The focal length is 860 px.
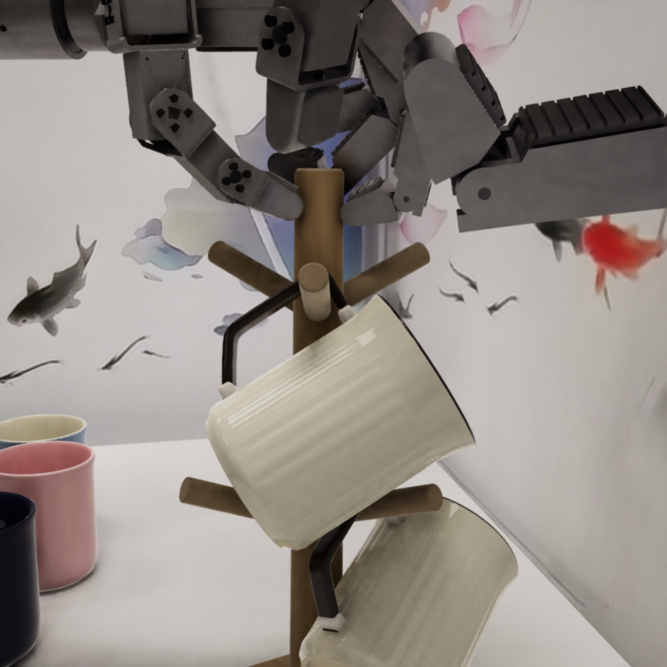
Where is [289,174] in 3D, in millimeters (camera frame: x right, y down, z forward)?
(-23, -82, 446)

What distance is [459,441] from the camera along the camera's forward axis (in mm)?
375

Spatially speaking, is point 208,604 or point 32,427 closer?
point 208,604

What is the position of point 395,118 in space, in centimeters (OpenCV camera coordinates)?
(3.0, -10.6, 42.6)

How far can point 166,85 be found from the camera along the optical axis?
1.210 ft

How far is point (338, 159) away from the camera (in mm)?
438

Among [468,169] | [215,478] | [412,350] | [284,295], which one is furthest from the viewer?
[215,478]

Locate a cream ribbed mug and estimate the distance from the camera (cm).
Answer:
(309, 410), 36.2 cm

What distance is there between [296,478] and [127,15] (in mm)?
205

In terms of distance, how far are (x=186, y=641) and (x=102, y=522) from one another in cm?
22.6

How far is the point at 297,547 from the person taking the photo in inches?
14.88

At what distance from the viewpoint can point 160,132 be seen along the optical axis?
369 millimetres

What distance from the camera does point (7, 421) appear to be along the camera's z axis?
75.4 centimetres

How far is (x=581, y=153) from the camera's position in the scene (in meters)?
0.187

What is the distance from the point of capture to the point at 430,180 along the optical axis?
40.8cm

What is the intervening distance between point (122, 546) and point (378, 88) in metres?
0.469

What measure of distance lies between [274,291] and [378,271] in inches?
2.15

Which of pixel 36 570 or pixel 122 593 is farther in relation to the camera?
pixel 122 593
